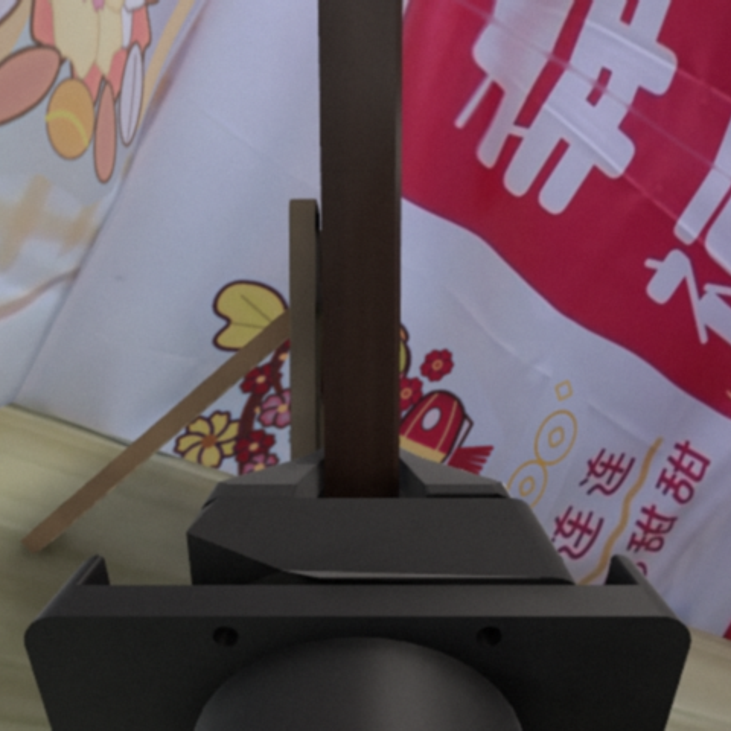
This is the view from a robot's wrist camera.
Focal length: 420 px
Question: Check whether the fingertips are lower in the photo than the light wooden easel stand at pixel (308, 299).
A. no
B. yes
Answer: B

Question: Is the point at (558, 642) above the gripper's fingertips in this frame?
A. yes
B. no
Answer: B

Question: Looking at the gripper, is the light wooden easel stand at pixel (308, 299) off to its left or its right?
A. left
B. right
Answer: A

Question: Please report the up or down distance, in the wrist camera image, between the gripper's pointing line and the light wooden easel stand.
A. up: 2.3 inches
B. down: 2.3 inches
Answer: A

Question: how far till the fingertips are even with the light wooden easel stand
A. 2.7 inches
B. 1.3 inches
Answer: B

